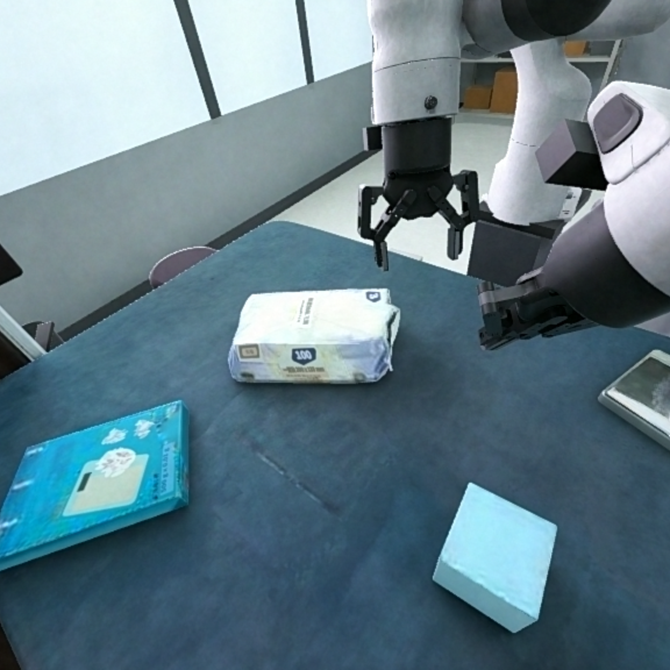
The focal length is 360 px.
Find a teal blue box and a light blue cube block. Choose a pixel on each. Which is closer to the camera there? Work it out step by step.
Teal blue box: pixel (137, 475), depth ≈ 39.8 cm
Light blue cube block: pixel (496, 571), depth ≈ 26.9 cm
Depths: 26.9 < 39.8
Answer: light blue cube block
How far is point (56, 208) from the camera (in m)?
1.517
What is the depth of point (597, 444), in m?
0.399
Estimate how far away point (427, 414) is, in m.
0.447
